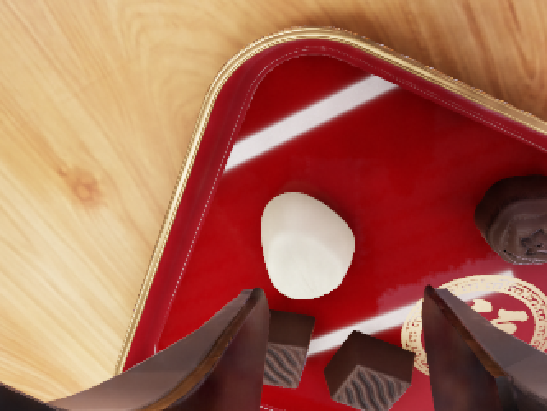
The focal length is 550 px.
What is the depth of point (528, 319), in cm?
20.0
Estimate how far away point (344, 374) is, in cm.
20.4
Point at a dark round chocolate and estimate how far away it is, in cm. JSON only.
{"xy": [514, 219], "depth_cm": 15.9}
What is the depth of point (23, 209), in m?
0.19
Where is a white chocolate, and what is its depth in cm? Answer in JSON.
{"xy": [293, 258], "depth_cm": 16.5}
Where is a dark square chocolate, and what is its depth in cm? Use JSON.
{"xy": [368, 385], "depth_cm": 20.3}
